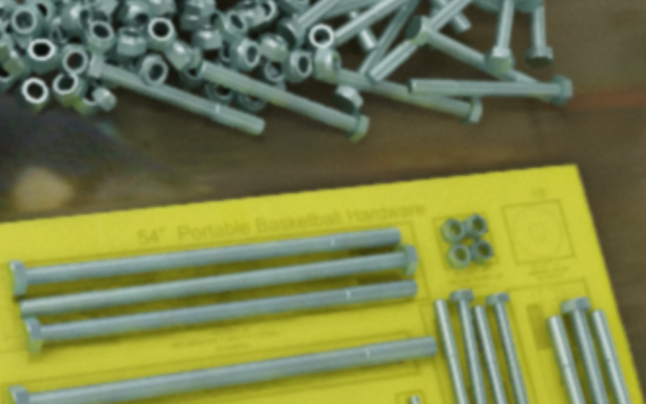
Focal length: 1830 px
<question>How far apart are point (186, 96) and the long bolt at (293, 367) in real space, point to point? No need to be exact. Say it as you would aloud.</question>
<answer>sixteen centimetres</answer>
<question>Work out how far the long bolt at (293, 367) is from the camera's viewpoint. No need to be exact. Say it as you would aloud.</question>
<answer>ninety-six centimetres</answer>
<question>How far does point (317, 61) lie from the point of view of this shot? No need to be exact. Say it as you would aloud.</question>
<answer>one hundred two centimetres</answer>
